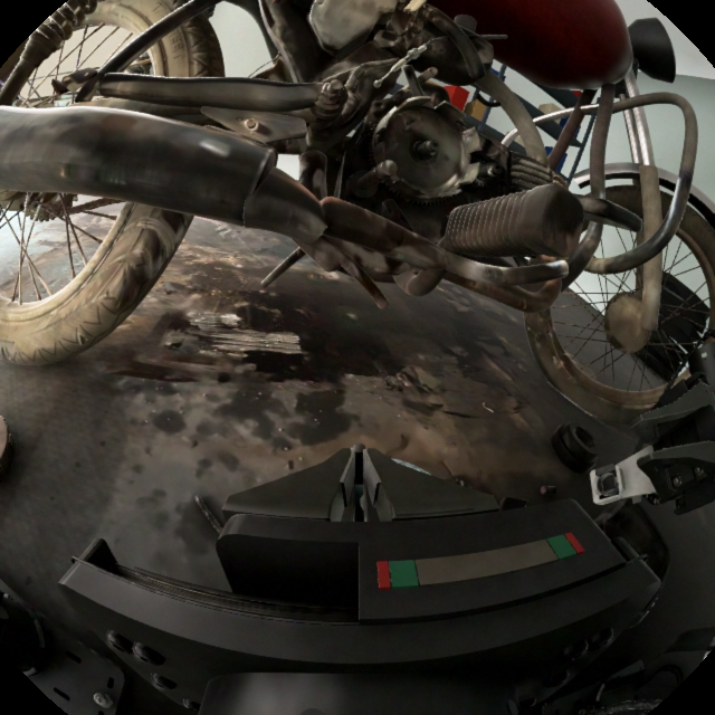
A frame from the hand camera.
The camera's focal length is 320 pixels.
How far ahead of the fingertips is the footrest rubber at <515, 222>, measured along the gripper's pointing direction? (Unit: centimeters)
That'd be 5.1 centimeters.
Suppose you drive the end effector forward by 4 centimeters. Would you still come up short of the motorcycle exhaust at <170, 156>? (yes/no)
yes
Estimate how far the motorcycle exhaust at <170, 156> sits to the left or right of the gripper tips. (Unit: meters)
For the motorcycle exhaust at <170, 156>: 0.117 meters to the left.
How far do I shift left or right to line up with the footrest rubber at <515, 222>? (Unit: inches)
Something like 3.5 inches to the right.
